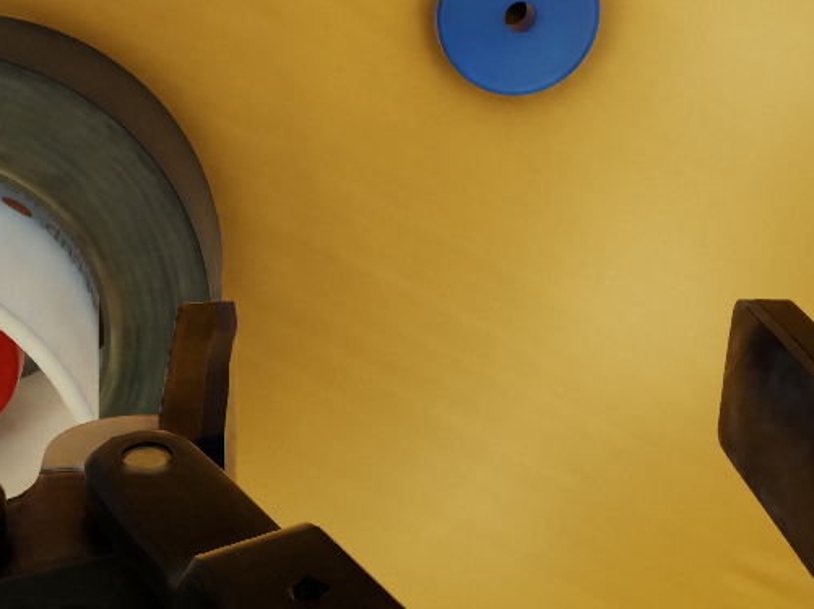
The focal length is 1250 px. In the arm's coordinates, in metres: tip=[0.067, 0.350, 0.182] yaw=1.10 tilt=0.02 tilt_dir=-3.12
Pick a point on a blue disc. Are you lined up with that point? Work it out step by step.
Blue disc: at (571, 30)
Where the gripper would land: (382, 107)
Offset right in the image ≈ 0.041 m
Offset up in the image ≈ 0.020 m
Image right, in the arm's axes = (cos(yaw), sin(yaw)) = (cos(1.10), sin(1.10)) = (0.454, 0.891)
Image up, in the arm's axes = (-sin(yaw), cos(yaw)) = (-0.891, 0.454)
Move = offset right · image right + offset up · image up = 0.041 · (0.454, 0.891) + 0.020 · (-0.891, 0.454) = (0.001, 0.046) m
Goal = tip + move = (0.067, 0.350) + (0.001, 0.046) = (0.068, 0.396) m
Distance to move = √(0.001² + 0.046²) = 0.046 m
Lined up (within 0.02 m)? 0.046 ≥ 0.02, so no
